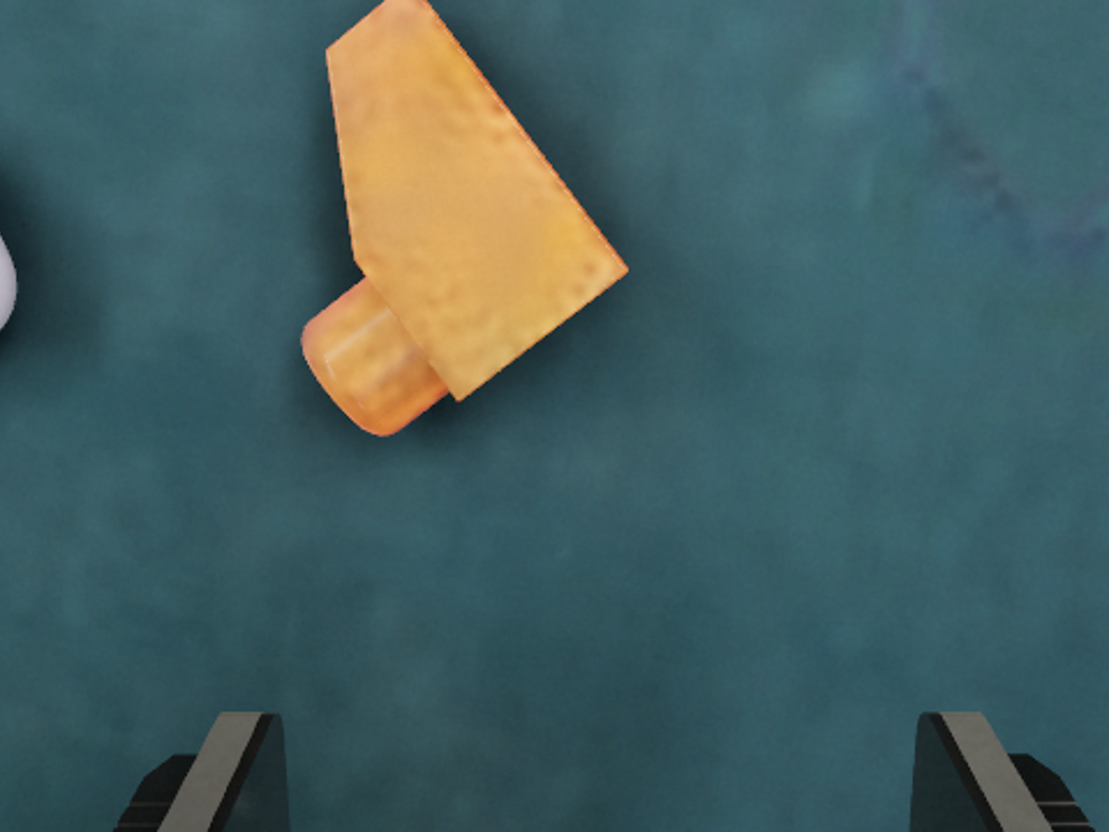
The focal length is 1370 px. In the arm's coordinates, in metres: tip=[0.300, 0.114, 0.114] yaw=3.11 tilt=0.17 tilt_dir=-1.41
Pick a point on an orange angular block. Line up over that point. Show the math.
Orange angular block: at (453, 153)
Where the gripper would land: (607, 575)
Error right in the image ≈ -0.027 m
Error up in the image ≈ 0.081 m
Image right, in the arm's axes = (cos(yaw), sin(yaw)) = (cos(3.11), sin(3.11)) = (-1.000, 0.032)
Image up, in the arm's axes = (-sin(yaw), cos(yaw)) = (-0.032, -1.000)
Move = error right × image right + error up × image up = -0.027 × (-1.000, 0.032) + 0.081 × (-0.032, -1.000) = (0.024, -0.082) m
New position = tip + move = (0.300, 0.114) + (0.024, -0.082) = (0.324, 0.032) m
Length of the move = √(0.024² + (-0.082)²) = 0.085 m
Already lined up (within 0.02 m)? 0.085 ≥ 0.02, so no
